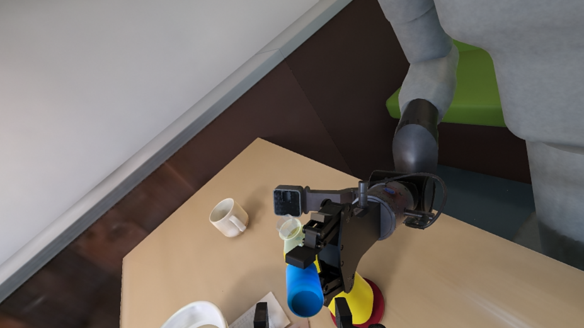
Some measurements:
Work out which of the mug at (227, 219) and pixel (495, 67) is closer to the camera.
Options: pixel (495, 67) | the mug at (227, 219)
pixel (495, 67)

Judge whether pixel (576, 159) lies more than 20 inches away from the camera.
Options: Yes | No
No

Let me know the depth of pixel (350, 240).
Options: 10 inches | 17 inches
10 inches

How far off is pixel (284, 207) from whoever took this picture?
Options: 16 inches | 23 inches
16 inches

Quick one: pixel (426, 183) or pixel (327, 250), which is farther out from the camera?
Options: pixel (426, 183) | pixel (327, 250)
pixel (426, 183)

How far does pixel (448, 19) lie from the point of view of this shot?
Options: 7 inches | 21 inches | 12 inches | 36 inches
12 inches

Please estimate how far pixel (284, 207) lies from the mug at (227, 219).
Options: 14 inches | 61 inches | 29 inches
14 inches

